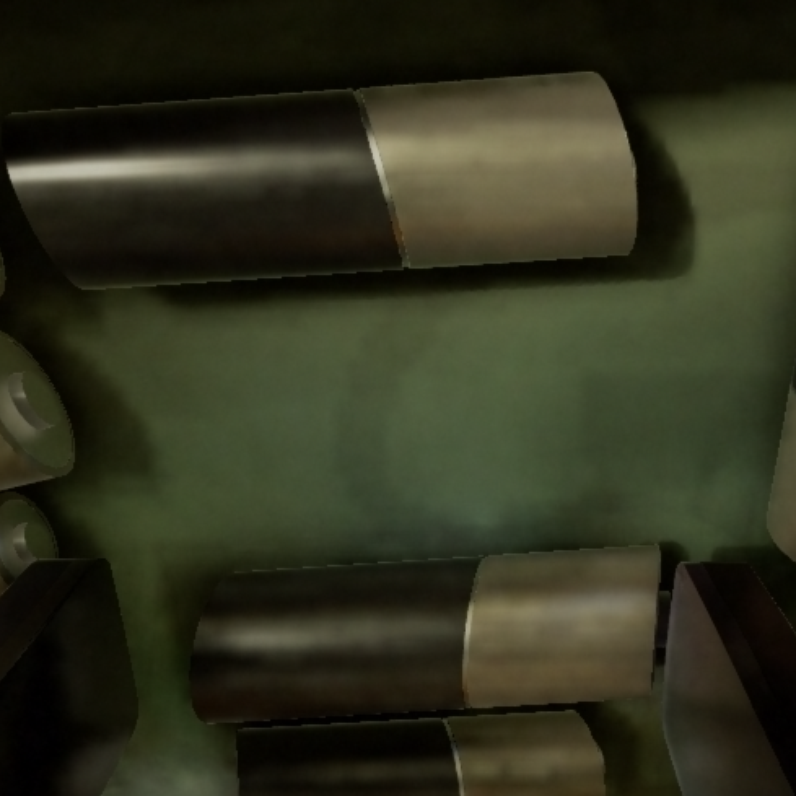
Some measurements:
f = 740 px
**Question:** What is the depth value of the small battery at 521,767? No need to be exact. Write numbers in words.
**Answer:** three inches

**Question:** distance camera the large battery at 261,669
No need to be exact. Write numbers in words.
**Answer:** three inches

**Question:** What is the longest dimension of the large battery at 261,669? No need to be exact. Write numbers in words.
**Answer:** two inches

